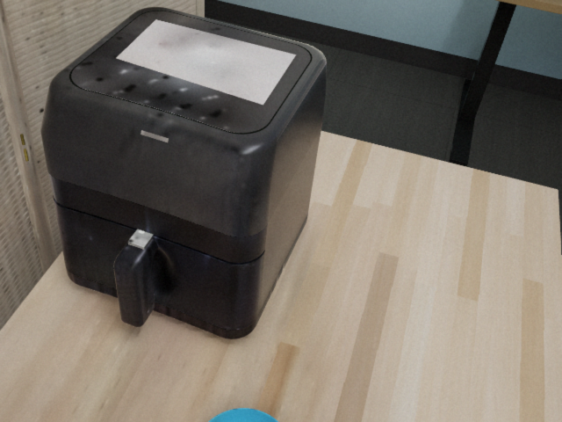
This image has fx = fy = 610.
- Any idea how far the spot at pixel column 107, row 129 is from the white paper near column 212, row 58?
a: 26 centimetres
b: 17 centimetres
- b
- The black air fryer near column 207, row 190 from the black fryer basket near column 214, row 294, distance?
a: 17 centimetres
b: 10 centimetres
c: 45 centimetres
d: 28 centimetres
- a
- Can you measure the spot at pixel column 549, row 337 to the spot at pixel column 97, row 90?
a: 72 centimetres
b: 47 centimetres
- a
